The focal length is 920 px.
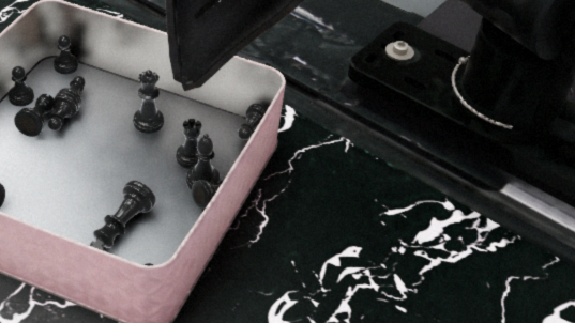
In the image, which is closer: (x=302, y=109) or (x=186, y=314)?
(x=186, y=314)

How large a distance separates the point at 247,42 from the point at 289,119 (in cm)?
23.2

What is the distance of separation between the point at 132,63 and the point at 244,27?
234 mm

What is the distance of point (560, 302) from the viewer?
1.666 ft

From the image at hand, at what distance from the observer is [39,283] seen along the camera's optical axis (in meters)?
0.470

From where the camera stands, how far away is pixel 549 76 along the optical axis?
53.7 centimetres

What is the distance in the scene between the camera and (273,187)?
0.546 meters

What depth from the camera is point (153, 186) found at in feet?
1.730

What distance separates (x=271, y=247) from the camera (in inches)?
20.15

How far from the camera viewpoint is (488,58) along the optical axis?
54.7 centimetres

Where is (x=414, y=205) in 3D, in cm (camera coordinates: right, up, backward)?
(7.4, -2.6, -54.8)

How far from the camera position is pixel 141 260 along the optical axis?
0.488m

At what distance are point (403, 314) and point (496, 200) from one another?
115mm

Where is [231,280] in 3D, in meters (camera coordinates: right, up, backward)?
(-0.030, -0.064, -0.492)

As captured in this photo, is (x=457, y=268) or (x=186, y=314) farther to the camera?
(x=457, y=268)

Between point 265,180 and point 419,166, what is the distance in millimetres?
101

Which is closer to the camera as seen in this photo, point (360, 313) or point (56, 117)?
point (360, 313)
